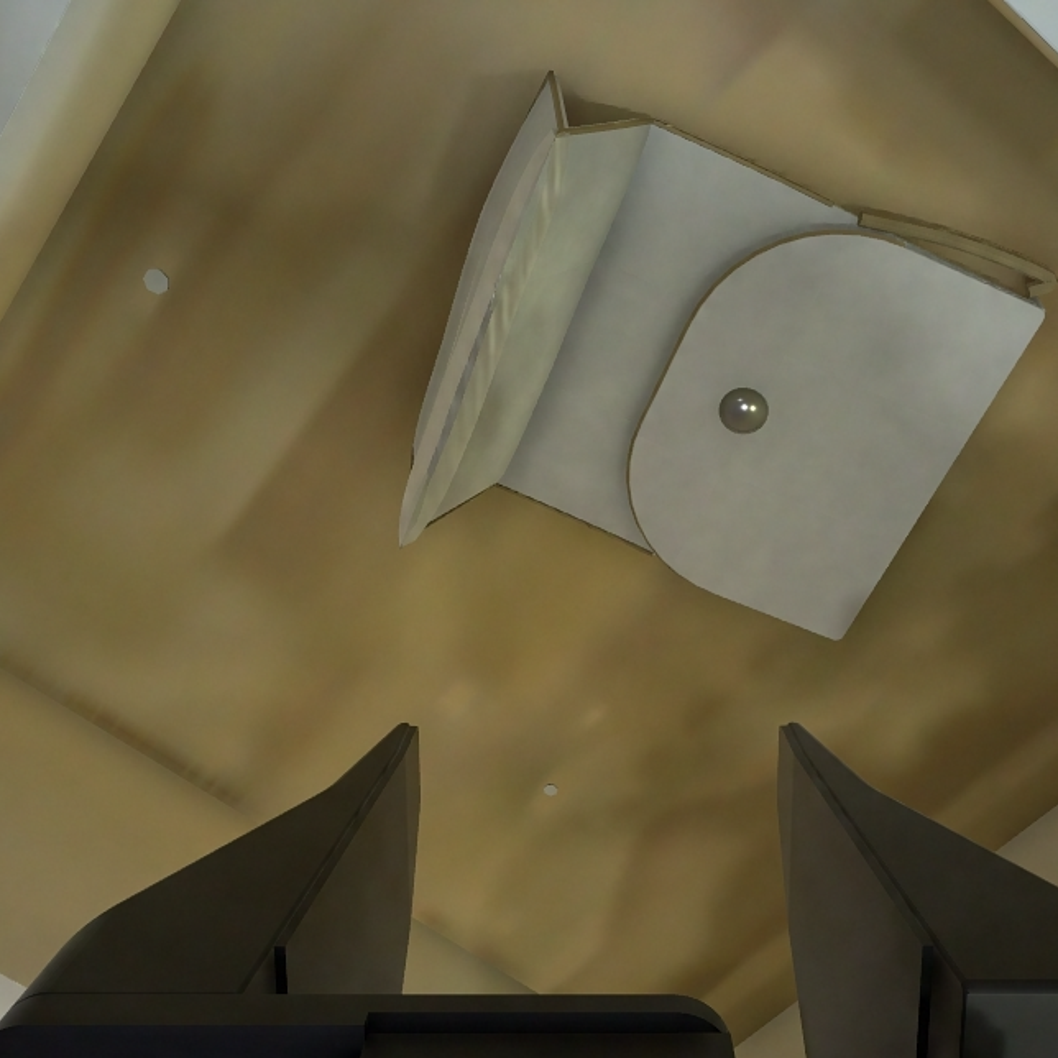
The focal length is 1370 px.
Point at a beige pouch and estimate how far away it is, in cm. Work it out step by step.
Position in the image: (562, 377)
Edges: (453, 300), (936, 490)
Span in the image = √((936 − 453)² + (490 − 300)²) = 519 px
Actual span ≈ 11.6 cm
Depth = focal length × actual span ÷ span in the image = 1370 × 11.6 ÷ 519 = 30.6 cm
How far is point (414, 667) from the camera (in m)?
0.361
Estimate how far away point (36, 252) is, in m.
0.306
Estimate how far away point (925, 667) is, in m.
0.349
